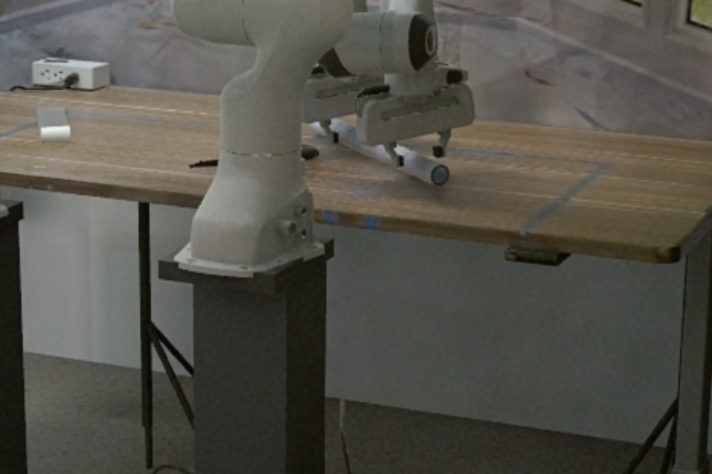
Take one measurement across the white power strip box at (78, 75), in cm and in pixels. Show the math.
Physical size ≈ 15.5 cm
Endpoints: (32, 71), (109, 78)
Size in the image = √((109 - 32)² + (78 - 71)²) = 77 px
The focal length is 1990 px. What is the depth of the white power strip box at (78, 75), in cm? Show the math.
Depth = focal length × physical size / size in the image = 1990 × 15.5 / 77 = 400.6 cm
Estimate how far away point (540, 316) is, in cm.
452.2
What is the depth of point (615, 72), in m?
3.56
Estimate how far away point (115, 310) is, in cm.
496.8
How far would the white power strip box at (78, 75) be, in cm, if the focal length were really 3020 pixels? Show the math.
Depth = focal length × physical size / size in the image = 3020 × 15.5 / 77 = 607.9 cm
